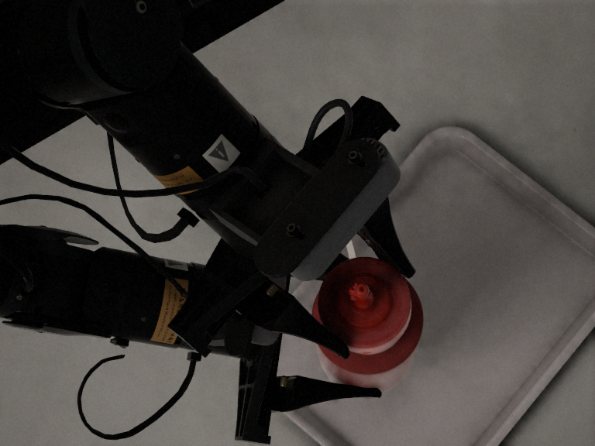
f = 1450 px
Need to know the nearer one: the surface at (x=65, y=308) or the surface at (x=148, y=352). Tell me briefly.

The closer one is the surface at (x=65, y=308).

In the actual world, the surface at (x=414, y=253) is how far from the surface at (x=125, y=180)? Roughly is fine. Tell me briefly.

Approximately 9 inches.

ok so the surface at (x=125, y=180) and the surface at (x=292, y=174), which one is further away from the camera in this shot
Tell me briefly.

Farther: the surface at (x=125, y=180)

